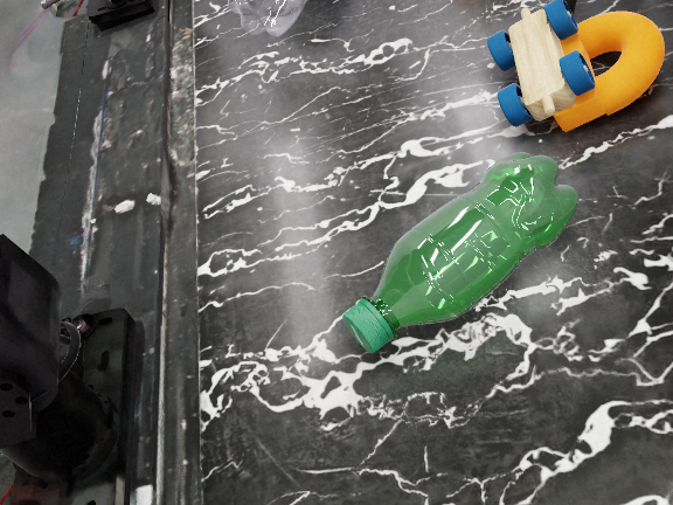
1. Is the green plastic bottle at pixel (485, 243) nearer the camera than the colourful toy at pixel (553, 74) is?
Yep.
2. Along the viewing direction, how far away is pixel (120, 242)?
~662 mm.
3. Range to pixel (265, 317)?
~568 mm.
